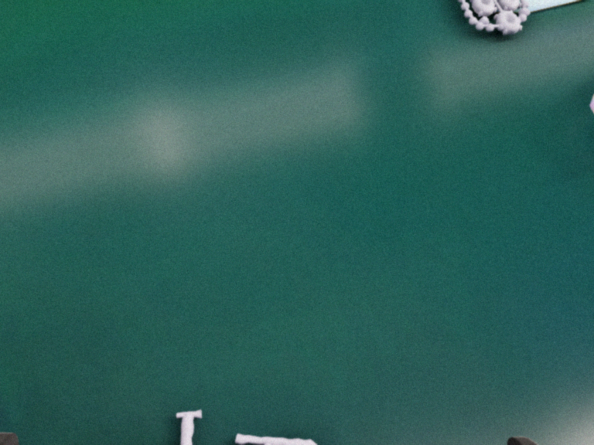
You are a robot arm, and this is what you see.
The depth of the spot at pixel (73, 288) is 161 mm.
Of the two, the spot at pixel (588, 253) and the spot at pixel (541, 39), the farther is the spot at pixel (541, 39).
The spot at pixel (228, 214) has a depth from the camera of 173 mm.
In this image, the depth of the spot at pixel (32, 385) is roughly 150 mm.
Judging by eye, the spot at pixel (121, 125) is 184 mm from the camera.
Judging by eye, the spot at pixel (317, 122) is 188 mm from the camera.
